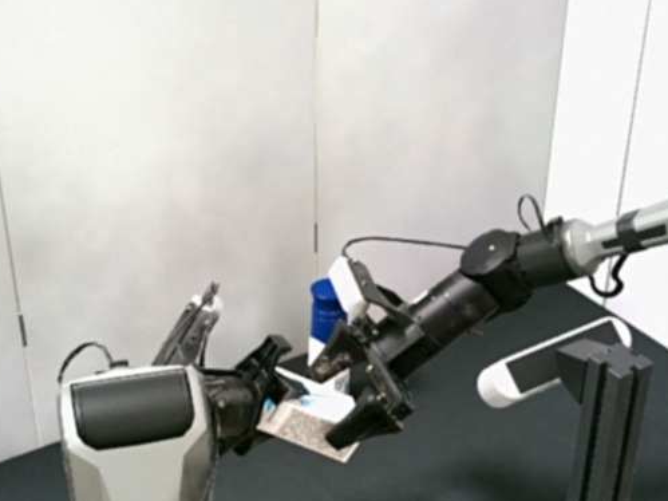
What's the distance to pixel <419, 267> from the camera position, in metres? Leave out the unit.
1.68
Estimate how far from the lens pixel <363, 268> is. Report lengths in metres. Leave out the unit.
1.20
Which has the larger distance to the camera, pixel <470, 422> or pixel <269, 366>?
pixel <470, 422>
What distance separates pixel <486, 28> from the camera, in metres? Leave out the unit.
1.56
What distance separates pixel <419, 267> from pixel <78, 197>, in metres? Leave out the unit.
0.55
